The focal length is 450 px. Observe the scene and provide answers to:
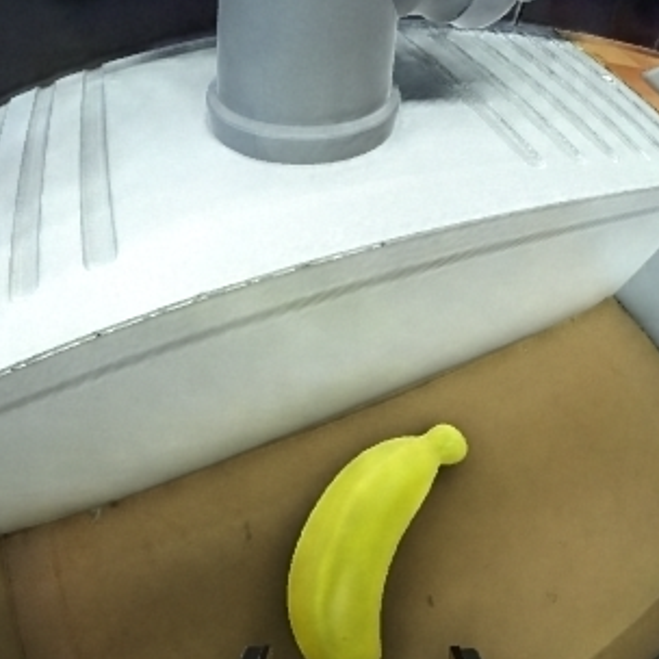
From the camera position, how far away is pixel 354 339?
12.3cm

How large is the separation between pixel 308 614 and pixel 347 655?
0.053 ft

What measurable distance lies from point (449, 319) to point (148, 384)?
92 millimetres

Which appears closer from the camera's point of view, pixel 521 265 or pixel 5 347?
pixel 5 347

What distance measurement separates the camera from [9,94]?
0.118m

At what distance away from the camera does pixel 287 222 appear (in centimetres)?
8.9

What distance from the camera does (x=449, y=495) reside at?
153 millimetres

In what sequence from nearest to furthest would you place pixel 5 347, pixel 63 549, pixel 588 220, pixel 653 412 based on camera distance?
pixel 5 347 < pixel 588 220 < pixel 63 549 < pixel 653 412

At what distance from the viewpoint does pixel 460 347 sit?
0.563 ft

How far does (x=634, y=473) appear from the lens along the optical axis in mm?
154

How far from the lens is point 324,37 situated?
7.6cm

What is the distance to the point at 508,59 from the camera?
148 mm

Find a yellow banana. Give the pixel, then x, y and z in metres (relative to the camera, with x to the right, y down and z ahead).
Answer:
(330, 538), at (0.000, 0.058, 0.116)

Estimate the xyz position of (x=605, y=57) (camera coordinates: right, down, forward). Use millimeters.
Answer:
(136, -143, 171)

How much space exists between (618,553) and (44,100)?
0.265m

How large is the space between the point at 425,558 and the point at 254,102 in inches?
5.73

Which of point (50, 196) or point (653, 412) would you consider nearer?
point (50, 196)

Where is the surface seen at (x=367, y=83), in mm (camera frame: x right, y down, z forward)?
(7, -54, 89)
